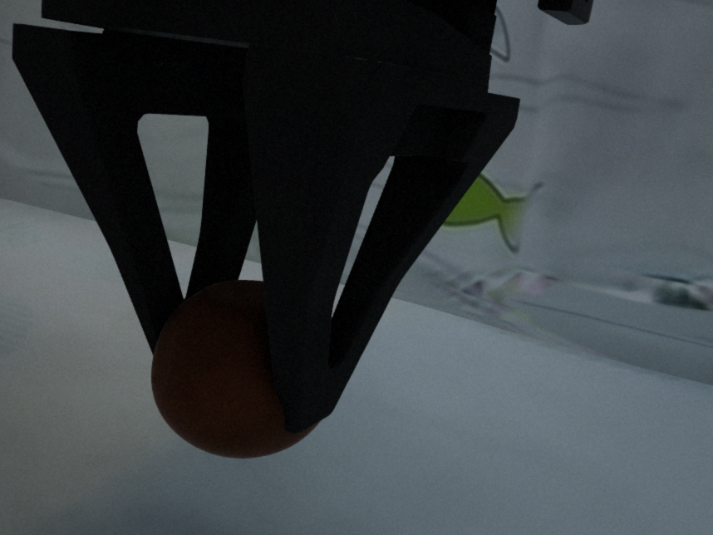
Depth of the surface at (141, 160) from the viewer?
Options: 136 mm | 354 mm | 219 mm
136 mm
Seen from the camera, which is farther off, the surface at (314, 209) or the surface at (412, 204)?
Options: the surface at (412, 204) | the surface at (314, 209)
the surface at (412, 204)
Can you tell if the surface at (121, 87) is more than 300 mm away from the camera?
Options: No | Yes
No
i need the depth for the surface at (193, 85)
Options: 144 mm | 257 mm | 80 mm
144 mm
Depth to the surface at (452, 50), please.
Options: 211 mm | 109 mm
109 mm
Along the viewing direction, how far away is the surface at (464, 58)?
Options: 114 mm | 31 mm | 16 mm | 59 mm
114 mm
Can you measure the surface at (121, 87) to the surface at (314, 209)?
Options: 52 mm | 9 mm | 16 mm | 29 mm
52 mm
